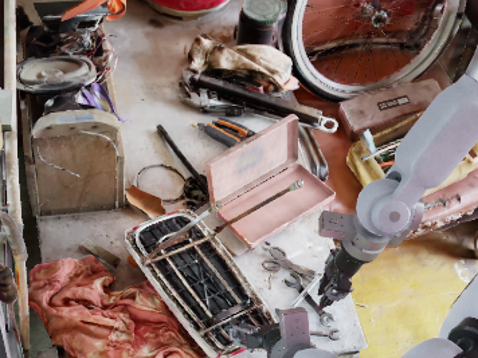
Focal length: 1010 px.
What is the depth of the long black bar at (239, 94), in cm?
233.3
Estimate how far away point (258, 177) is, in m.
2.182
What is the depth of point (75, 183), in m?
2.043
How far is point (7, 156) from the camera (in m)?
1.868
